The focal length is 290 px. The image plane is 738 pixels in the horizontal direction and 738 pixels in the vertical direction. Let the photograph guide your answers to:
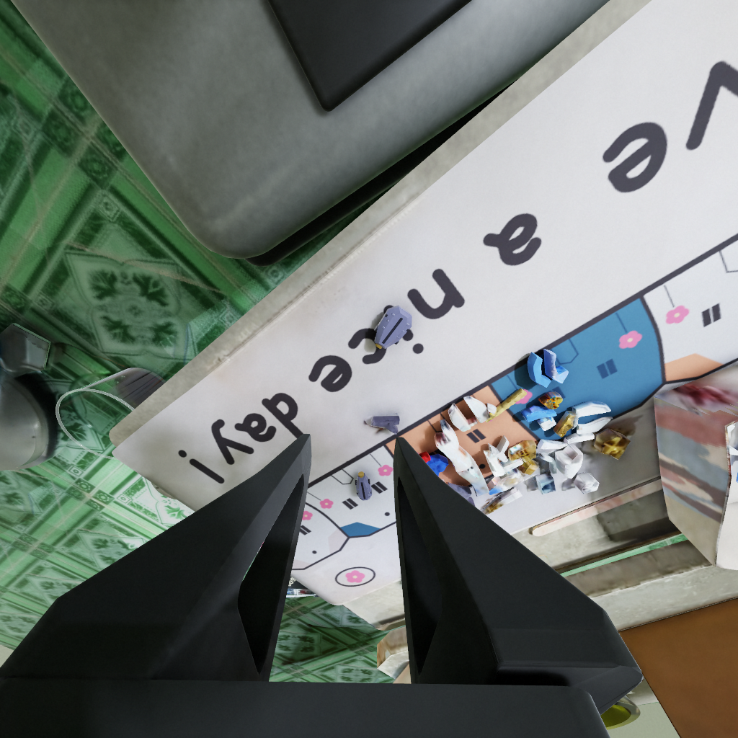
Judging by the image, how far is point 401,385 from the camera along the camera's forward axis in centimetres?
20.7

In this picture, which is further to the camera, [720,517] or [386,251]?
[720,517]

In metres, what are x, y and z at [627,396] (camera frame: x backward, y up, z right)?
(-0.207, -0.019, 0.185)

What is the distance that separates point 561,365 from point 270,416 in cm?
21.2

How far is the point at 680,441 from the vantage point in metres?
0.20

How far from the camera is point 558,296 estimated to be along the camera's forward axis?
176 mm

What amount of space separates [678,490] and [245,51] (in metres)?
0.42

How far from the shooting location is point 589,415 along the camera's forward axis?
0.705 feet

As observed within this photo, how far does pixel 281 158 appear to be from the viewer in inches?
7.46

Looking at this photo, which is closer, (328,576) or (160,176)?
(160,176)

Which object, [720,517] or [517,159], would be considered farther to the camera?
[720,517]

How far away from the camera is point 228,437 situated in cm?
23.2

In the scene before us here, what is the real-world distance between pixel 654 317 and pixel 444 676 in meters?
0.23

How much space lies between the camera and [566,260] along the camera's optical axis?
167 mm

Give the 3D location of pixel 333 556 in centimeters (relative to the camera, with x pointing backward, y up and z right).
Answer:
(-30.0, -19.4, -3.7)

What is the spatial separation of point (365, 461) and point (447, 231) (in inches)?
7.05

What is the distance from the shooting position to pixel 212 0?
157 mm
